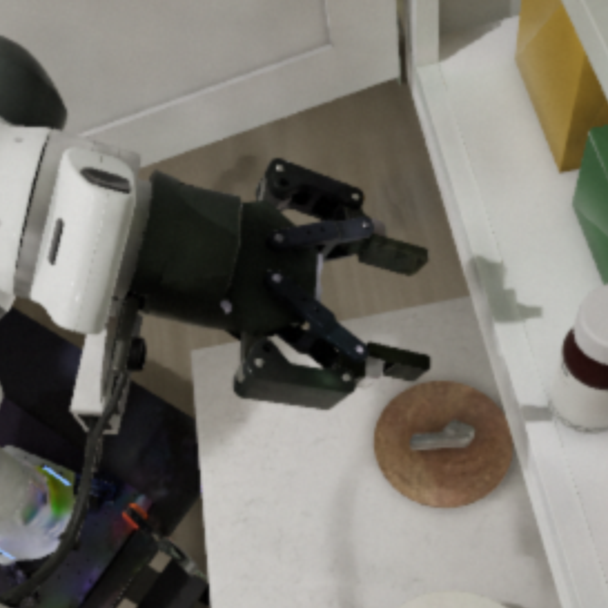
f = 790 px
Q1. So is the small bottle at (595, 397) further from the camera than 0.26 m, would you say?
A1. Yes

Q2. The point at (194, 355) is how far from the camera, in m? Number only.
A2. 1.238

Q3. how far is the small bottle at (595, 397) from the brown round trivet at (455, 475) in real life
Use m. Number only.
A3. 0.614

